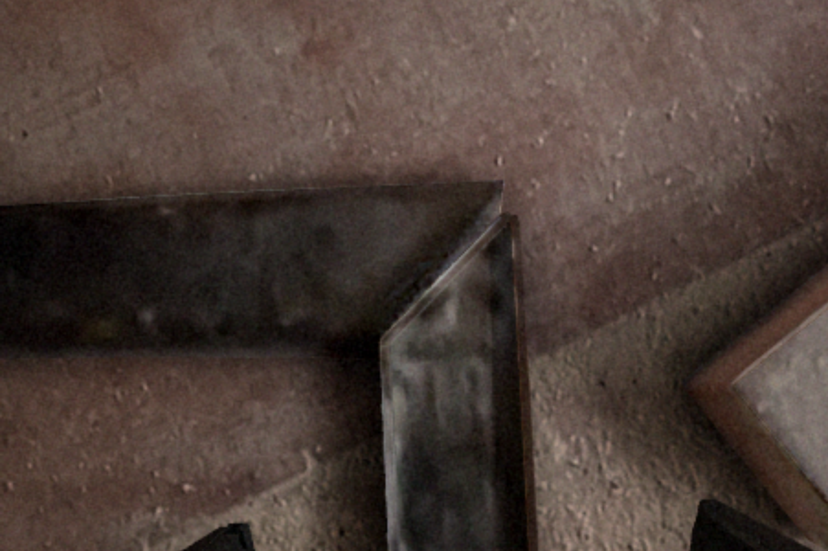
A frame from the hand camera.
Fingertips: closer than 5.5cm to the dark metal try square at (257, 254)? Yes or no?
No
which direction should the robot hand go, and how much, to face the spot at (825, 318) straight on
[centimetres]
right by 8, up by 3
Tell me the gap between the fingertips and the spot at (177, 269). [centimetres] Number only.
11
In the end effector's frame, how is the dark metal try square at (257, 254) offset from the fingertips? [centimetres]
left by 6, up by 4, forward by 7
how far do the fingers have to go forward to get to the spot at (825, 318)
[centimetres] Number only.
3
